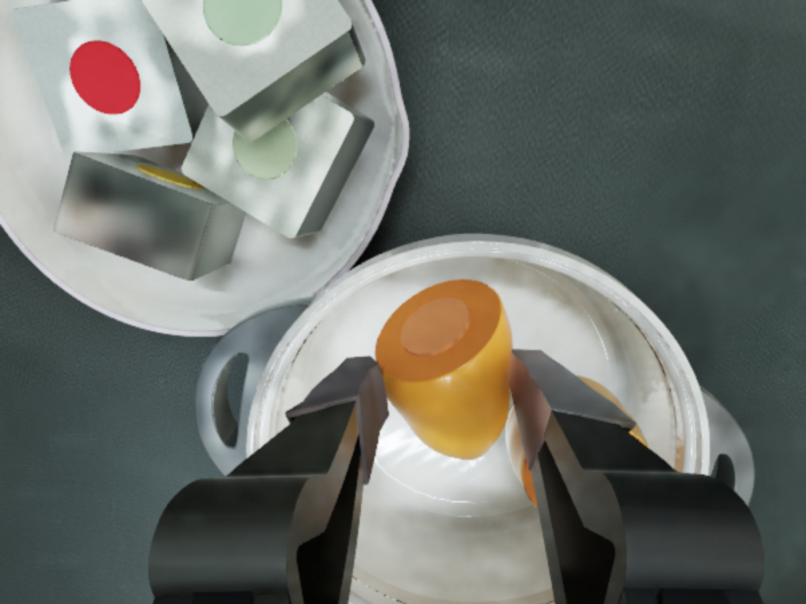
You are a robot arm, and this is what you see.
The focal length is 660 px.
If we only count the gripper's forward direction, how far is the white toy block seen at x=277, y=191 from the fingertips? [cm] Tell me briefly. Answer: 2.9cm ahead.
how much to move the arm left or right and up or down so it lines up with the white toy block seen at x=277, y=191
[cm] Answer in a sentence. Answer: That's 4.6cm left and 3.7cm up.
